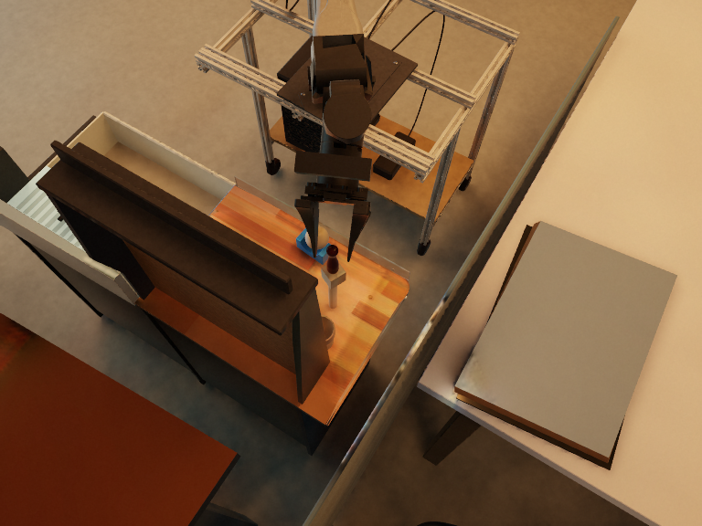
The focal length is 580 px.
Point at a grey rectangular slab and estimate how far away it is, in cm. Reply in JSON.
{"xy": [609, 302], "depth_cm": 83.2}
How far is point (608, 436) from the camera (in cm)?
74.8
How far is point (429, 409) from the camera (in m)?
1.473
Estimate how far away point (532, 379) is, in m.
0.780
